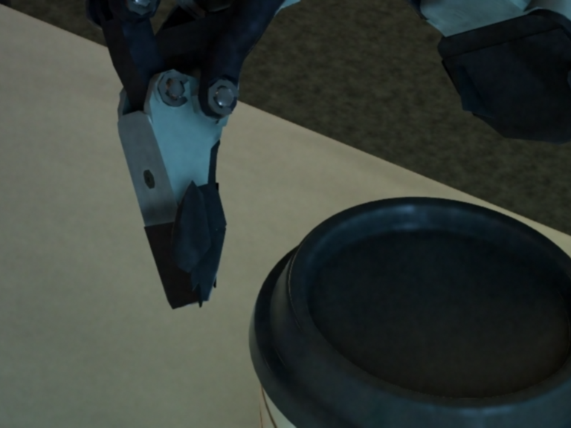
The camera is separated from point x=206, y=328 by 89.8 centimetres.
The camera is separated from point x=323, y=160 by 96.9 centimetres.
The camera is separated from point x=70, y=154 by 95.5 centimetres.
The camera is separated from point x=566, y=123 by 74.2 centimetres.
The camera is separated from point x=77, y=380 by 87.4 centimetres.
